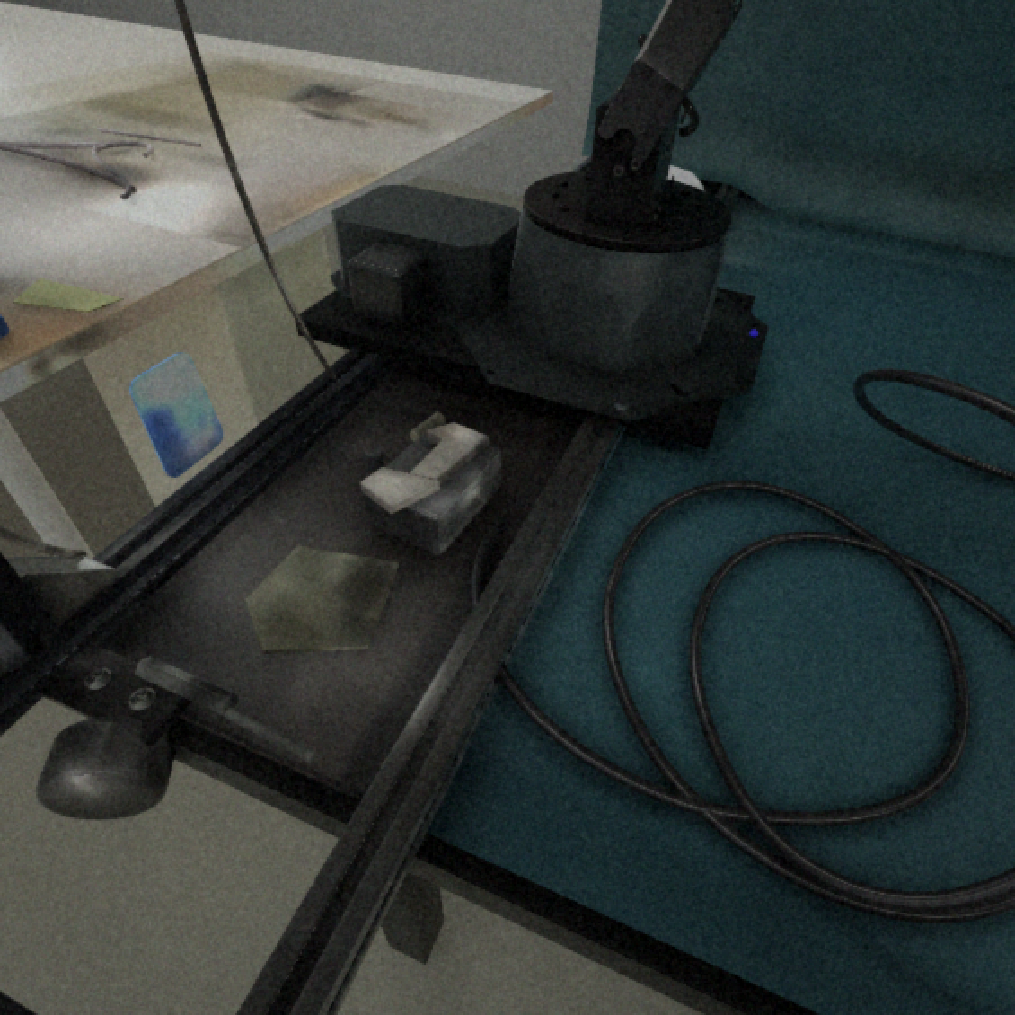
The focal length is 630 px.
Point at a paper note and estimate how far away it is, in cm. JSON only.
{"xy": [76, 302], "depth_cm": 48.6}
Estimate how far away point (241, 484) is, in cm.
30.8
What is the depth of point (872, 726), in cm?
25.2
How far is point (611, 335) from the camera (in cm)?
36.0
